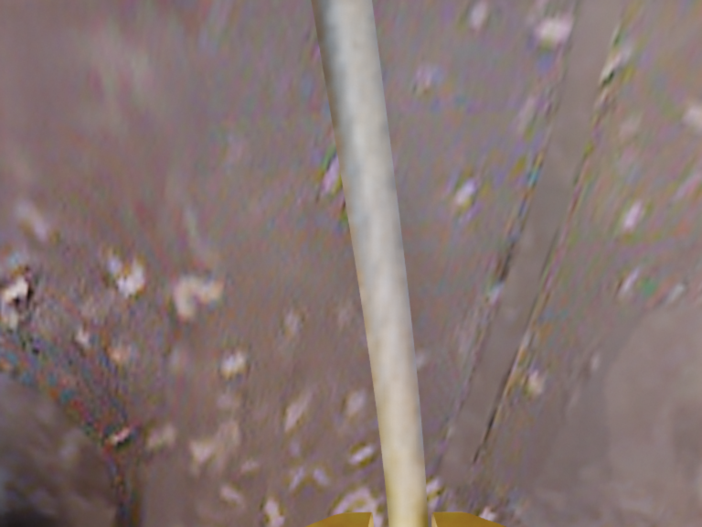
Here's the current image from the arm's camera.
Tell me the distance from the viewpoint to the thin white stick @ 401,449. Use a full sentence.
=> Looking through the camera, the thin white stick @ 401,449 is about 80 mm away.
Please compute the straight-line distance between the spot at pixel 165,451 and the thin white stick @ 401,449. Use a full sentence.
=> A string stretched from the spot at pixel 165,451 to the thin white stick @ 401,449 would measure 150 mm.
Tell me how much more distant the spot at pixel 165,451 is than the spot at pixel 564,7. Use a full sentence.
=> The depth of the spot at pixel 165,451 minus the depth of the spot at pixel 564,7 comes out to 43 mm.
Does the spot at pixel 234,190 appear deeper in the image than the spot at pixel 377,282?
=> yes
